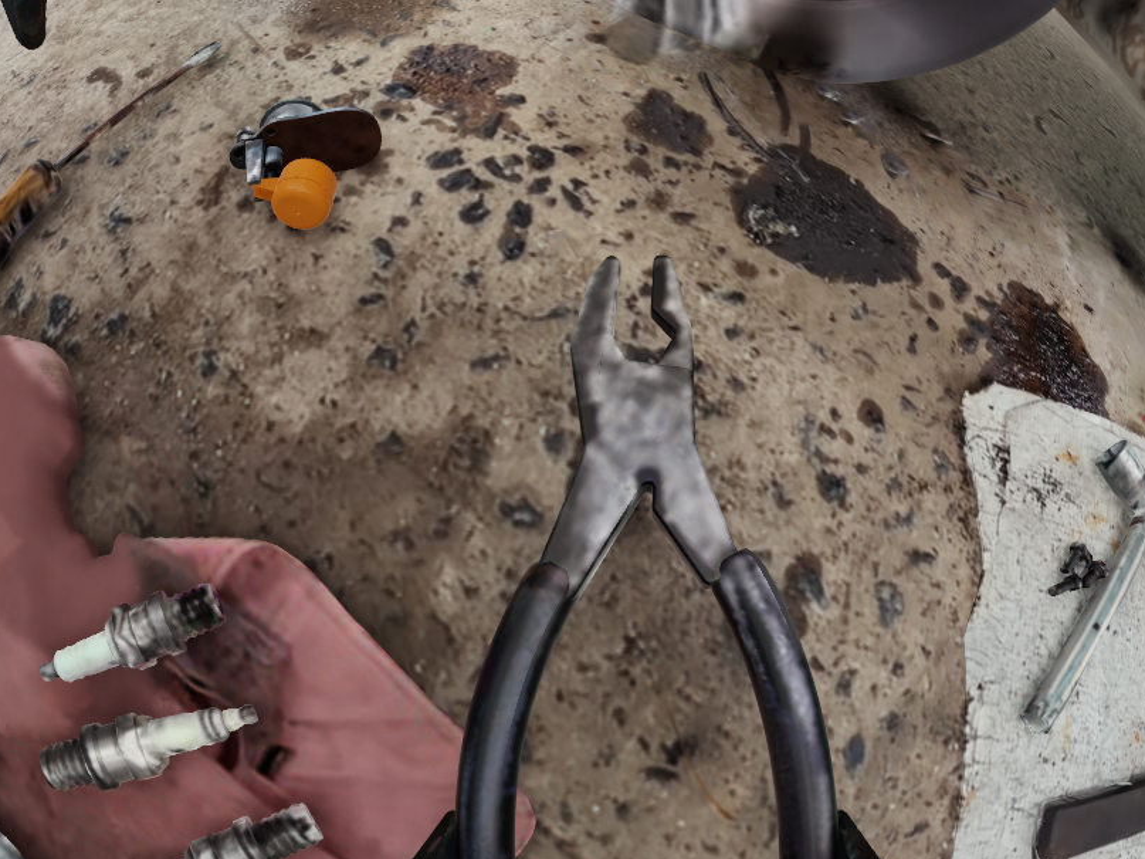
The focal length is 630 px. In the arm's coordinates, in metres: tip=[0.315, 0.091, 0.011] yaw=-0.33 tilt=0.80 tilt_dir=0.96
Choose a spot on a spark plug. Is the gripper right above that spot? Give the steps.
Spark plug: pixel (122, 642)
Going straight down, the gripper lands at: (570, 756)
Offset right in the image ≈ -0.141 m
Offset up in the image ≈ 0.017 m
Image right, in the arm's axes = (cos(yaw), sin(yaw)) = (cos(-0.33), sin(-0.33)) = (0.946, -0.324)
Image up, in the arm's axes = (-sin(yaw), cos(yaw)) = (0.324, 0.946)
Move = offset right × image right + offset up × image up = -0.141 × (0.946, -0.324) + 0.017 × (0.324, 0.946) = (-0.128, 0.062) m
Target = tip + move = (0.315, 0.091) + (-0.128, 0.062) = (0.187, 0.153) m
Distance to move = √((-0.128)² + 0.062²) = 0.142 m
Lined up (within 0.02 m)? 0.142 ≥ 0.02, so no
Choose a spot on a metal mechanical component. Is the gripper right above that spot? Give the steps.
Metal mechanical component: pixel (346, 138)
Going straight down, the gripper lands at: (570, 756)
Offset right in the image ≈ -0.116 m
Offset up in the image ≈ 0.232 m
Image right, in the arm's axes = (cos(yaw), sin(yaw)) = (cos(-0.33), sin(-0.33)) = (0.946, -0.324)
Image up, in the arm's axes = (-sin(yaw), cos(yaw)) = (0.324, 0.946)
Move = offset right × image right + offset up × image up = -0.116 × (0.946, -0.324) + 0.232 × (0.324, 0.946) = (-0.035, 0.257) m
Target = tip + move = (0.315, 0.091) + (-0.035, 0.257) = (0.280, 0.348) m
Distance to move = √((-0.035)² + 0.257²) = 0.259 m
Lined up (within 0.02 m)? 0.259 ≥ 0.02, so no
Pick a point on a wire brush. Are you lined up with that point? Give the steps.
Wire brush: pixel (1113, 810)
Going straight down, the gripper lands at: (570, 756)
Offset right in the image ≈ 0.262 m
Offset up in the image ≈ -0.073 m
Image right, in the arm's axes = (cos(yaw), sin(yaw)) = (cos(-0.33), sin(-0.33)) = (0.946, -0.324)
Image up, in the arm's axes = (-sin(yaw), cos(yaw)) = (0.324, 0.946)
Move = offset right × image right + offset up × image up = 0.262 × (0.946, -0.324) + (-0.073) × (0.324, 0.946) = (0.224, -0.154) m
Target = tip + move = (0.315, 0.091) + (0.224, -0.154) = (0.539, -0.063) m
Distance to move = √(0.224² + (-0.154)²) = 0.272 m
Lined up (within 0.02 m)? 0.272 ≥ 0.02, so no
